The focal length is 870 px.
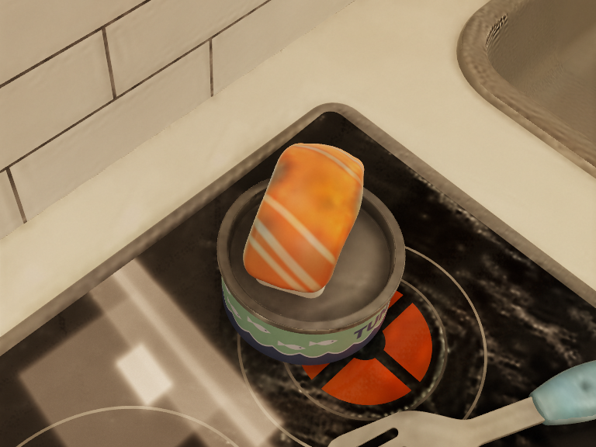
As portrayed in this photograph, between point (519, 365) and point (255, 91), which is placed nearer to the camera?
point (519, 365)

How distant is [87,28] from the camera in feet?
0.99

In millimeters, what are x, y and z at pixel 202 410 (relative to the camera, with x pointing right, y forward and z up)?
(-33, 301, -65)

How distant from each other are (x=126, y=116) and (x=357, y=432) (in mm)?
154

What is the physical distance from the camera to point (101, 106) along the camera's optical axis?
33.4cm

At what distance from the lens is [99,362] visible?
309 mm

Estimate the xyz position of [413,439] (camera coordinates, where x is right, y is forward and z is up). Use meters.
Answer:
(0.038, 0.286, -0.071)

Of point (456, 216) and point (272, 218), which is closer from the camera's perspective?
point (272, 218)

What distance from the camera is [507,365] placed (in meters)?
0.32

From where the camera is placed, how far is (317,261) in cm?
27.7

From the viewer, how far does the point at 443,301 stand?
0.33 meters

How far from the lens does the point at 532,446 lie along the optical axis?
0.30 meters

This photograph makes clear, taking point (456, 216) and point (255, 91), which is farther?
point (255, 91)

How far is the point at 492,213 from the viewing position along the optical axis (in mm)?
357

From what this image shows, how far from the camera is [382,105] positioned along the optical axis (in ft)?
1.28

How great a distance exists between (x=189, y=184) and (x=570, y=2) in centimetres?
24.5

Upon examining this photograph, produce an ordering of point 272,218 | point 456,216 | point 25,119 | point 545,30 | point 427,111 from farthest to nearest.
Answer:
point 545,30, point 427,111, point 456,216, point 25,119, point 272,218

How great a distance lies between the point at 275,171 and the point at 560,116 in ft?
0.82

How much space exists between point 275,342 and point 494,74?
17.5 cm

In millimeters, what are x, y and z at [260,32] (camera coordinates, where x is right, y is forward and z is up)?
(-17, 384, 84)

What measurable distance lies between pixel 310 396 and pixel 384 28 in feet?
0.64

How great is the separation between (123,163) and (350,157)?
11.1 centimetres

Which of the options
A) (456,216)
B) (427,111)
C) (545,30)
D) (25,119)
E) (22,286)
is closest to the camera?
(25,119)
